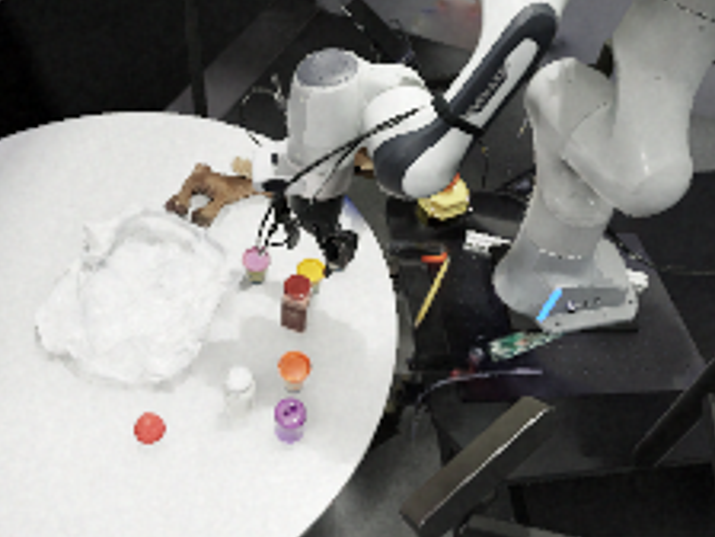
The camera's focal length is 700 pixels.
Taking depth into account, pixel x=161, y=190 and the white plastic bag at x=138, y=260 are 0.18 metres apart.
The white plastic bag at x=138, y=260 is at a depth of 1.22 metres.
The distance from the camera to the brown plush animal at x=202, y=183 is 1.30 metres.
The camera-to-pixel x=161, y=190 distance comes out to 1.34 metres.
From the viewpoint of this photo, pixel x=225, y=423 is 1.06 metres away.
